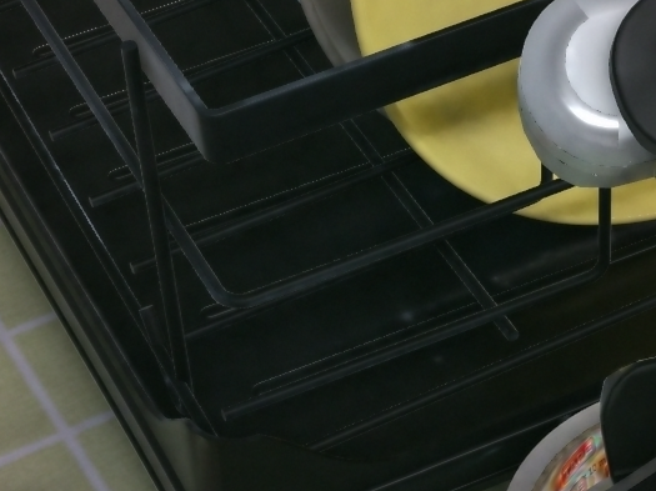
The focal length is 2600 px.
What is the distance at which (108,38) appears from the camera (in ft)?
2.171

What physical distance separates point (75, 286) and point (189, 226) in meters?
0.037

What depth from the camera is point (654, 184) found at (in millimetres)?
630

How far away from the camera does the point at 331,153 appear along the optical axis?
25.87 inches

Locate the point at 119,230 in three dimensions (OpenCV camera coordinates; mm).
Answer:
(-52, -4, 641)

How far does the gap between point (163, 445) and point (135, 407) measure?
16 mm

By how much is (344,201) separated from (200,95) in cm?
5.9

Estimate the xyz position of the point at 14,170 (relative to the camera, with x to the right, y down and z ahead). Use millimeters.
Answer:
(-79, -19, 659)

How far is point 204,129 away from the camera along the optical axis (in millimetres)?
488

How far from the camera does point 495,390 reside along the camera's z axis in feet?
1.942

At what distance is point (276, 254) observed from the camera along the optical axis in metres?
0.631

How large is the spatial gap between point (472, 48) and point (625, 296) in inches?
4.97

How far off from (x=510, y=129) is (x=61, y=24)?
153 millimetres

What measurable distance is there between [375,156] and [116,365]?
0.262 ft

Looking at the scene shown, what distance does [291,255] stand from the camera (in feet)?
2.067

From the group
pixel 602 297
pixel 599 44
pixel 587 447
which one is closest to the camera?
pixel 599 44

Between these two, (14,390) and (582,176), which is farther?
(14,390)

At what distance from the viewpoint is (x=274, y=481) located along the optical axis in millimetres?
554

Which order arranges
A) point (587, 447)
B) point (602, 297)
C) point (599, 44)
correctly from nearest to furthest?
point (599, 44) → point (587, 447) → point (602, 297)

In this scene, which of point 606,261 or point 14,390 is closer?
point 606,261

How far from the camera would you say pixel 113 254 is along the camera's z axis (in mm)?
635

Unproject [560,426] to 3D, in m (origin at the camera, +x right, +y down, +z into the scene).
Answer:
(0.051, 0.040, 0.572)
